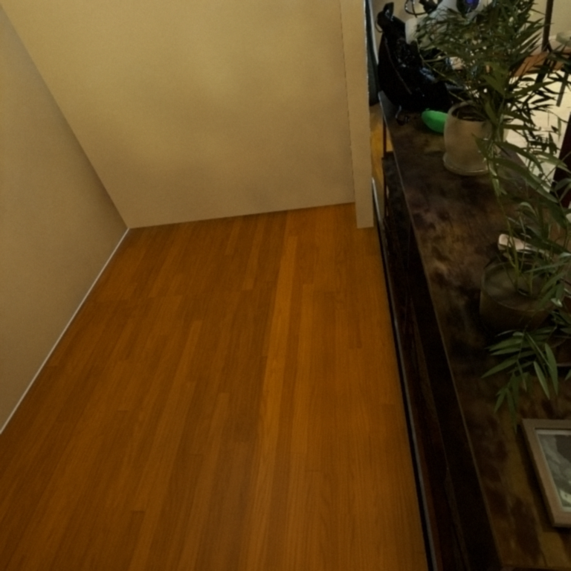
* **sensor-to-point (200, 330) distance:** 2.0 metres
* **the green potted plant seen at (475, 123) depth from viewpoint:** 1.0 metres
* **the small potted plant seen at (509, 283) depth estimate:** 0.7 metres
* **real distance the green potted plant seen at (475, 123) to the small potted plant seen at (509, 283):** 0.5 metres
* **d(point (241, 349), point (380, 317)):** 0.7 metres
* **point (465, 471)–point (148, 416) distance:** 1.3 metres
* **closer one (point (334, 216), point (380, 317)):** Point (380, 317)
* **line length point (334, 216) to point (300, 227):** 0.2 metres
